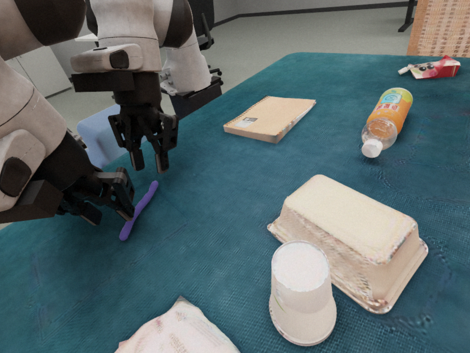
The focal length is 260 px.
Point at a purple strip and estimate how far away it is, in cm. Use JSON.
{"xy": [127, 226], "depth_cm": 42.2}
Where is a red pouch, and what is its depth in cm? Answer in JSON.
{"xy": [434, 71], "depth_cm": 67.0}
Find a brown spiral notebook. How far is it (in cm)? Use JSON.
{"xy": [271, 128], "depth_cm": 57.8}
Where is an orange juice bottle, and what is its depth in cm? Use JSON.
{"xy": [394, 101], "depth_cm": 49.9}
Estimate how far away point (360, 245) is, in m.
0.281
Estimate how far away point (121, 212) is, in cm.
37.0
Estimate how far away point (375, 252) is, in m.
0.271
